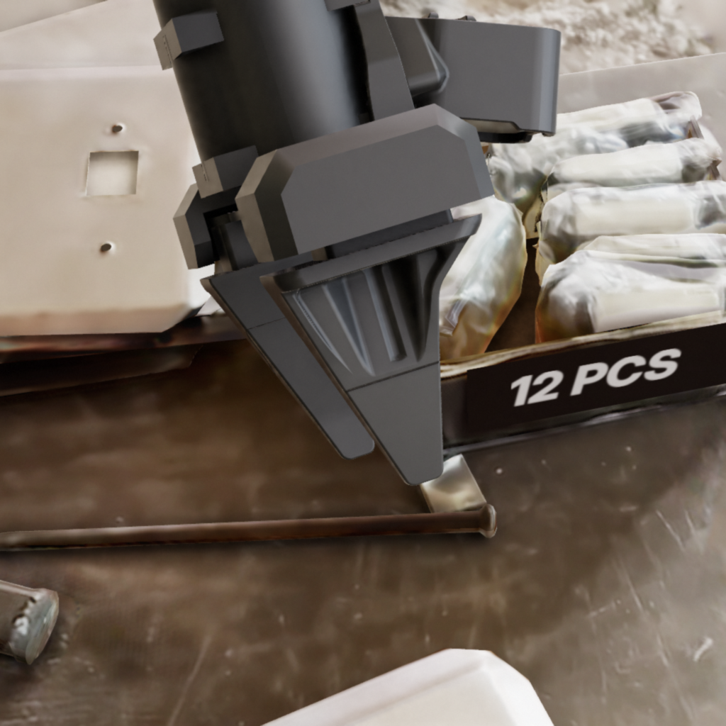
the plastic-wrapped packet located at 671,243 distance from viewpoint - 782 millimeters
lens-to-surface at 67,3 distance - 921 millimeters
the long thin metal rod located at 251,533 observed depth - 767 millimeters
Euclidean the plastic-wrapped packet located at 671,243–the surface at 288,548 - 186 millimeters
